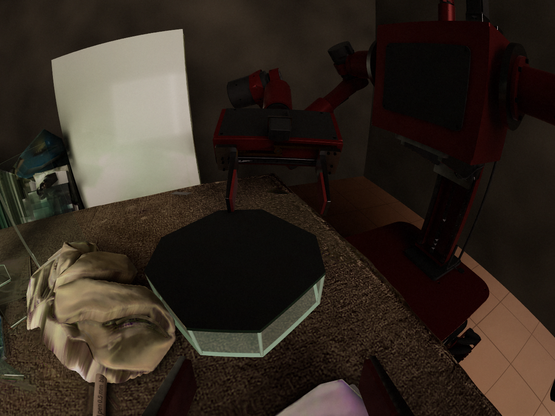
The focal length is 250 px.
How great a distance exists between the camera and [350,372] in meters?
0.15

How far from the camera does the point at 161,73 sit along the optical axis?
91.3 centimetres

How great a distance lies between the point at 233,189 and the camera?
9.88 inches

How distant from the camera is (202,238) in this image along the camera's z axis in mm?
222

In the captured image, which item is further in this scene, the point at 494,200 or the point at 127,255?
the point at 494,200

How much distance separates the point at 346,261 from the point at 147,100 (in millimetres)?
1085

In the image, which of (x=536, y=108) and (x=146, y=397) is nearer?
(x=146, y=397)

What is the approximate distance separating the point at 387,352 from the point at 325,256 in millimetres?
125

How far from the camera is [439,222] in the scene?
2.445 feet

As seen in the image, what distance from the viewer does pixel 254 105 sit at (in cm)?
171.1

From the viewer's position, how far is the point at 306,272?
0.18 m

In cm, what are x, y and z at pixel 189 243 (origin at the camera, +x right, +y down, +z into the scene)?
(-8.0, 3.2, 21.5)

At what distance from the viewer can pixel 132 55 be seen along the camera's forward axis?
82.9 cm

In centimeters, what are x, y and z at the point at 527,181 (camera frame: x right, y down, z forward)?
(131.4, -13.8, 82.8)

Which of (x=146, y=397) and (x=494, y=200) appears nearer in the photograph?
(x=146, y=397)

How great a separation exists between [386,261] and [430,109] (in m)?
0.57

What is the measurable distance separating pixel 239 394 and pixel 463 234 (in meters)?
1.72
